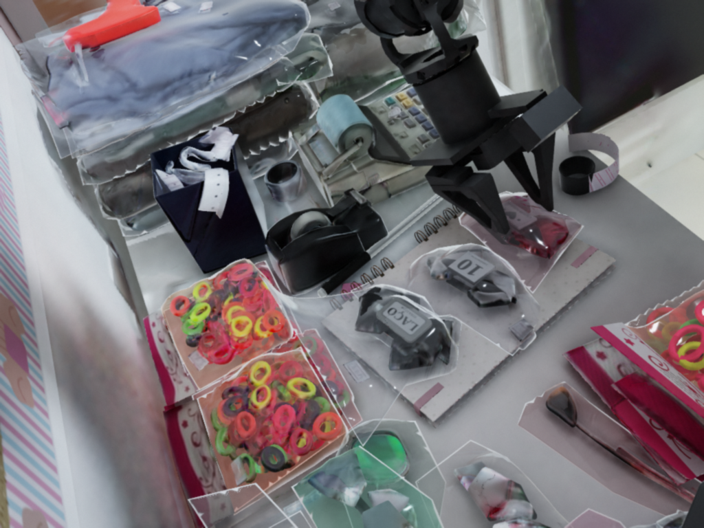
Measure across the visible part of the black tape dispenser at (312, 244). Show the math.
Actual size ~ 10.9 cm
Endpoints: (272, 267), (374, 209)
Size in the image = sqrt((374 - 272)**2 + (267 - 209)**2) = 117 px
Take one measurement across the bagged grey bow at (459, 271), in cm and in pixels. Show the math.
Actual size ~ 6.8 cm
Endpoints: (442, 316), (471, 243)
Size in the image = sqrt((471 - 442)**2 + (316 - 243)**2) = 79 px
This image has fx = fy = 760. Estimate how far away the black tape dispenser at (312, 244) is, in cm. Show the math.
Distance from the camera = focal length * actual size / size in the image = 760 * 10.9 / 117 = 70.8 cm
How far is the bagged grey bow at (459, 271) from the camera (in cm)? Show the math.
Distance from the camera = focal length * actual size / size in the image = 760 * 6.8 / 79 = 65.4 cm
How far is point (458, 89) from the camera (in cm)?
58.1
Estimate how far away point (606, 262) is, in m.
0.619
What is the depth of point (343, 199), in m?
0.712
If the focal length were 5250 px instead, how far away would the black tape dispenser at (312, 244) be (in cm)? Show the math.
Distance from the camera = focal length * actual size / size in the image = 5250 * 10.9 / 117 = 489.1 cm
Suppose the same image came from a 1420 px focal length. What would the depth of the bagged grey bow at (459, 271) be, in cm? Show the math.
Distance from the camera = focal length * actual size / size in the image = 1420 * 6.8 / 79 = 122.2 cm
